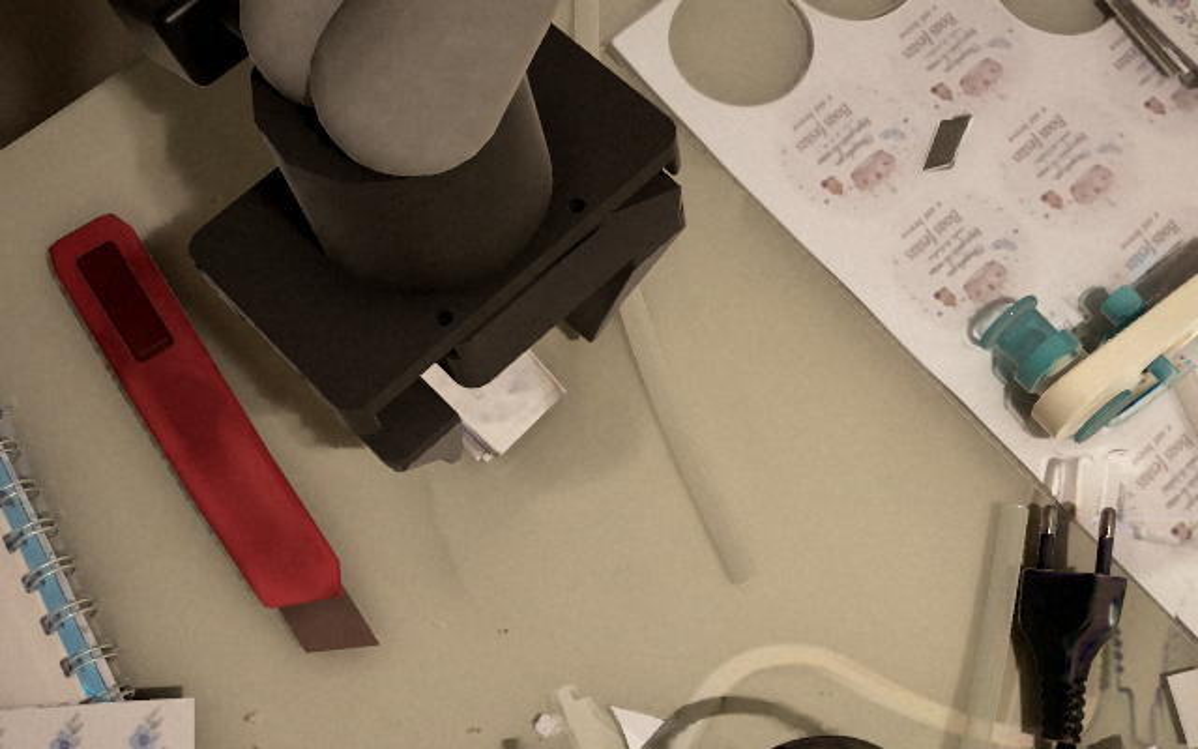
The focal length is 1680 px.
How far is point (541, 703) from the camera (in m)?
0.464
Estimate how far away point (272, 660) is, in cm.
46.3
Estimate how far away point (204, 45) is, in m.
0.405
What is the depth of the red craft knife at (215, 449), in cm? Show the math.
Real size ≈ 14.2 cm
Edges: (78, 228), (339, 649)
Apparent size = √((339 - 78)² + (649 - 228)²) = 495 px
Distance = focal length × real size / apparent size = 1680 × 14.2 / 495 = 48.2 cm
